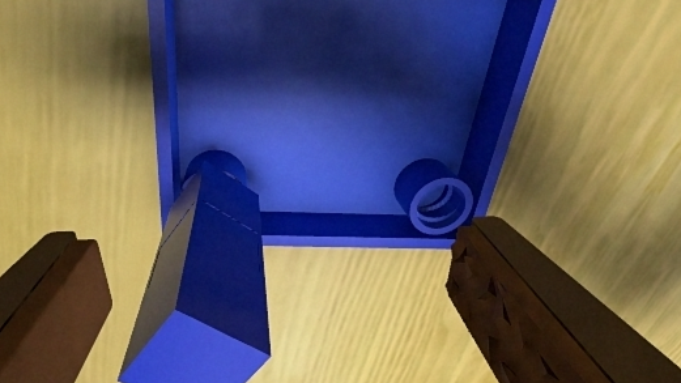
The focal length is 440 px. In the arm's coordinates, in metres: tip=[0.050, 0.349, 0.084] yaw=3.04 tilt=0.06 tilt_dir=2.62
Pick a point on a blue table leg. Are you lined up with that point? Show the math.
Blue table leg: at (201, 343)
Going straight down, the gripper lands at: (252, 70)
Error right in the image: about -0.019 m
Error up in the image: about -0.045 m
Image right, in the arm's axes = (cos(yaw), sin(yaw)) = (cos(3.04), sin(3.04)) = (-0.995, 0.101)
Image up, in the arm's axes = (-sin(yaw), cos(yaw)) = (-0.101, -0.995)
Move = error right * image right + error up * image up = -0.019 * (-0.995, 0.101) + (-0.045) * (-0.101, -0.995) = (0.023, 0.043) m
Target = tip + move = (0.050, 0.349) + (0.023, 0.043) = (0.073, 0.392) m
Distance to move = sqrt(0.023^2 + 0.043^2) = 0.049 m
Lined up (within 0.02 m)? 0.049 >= 0.02, so no
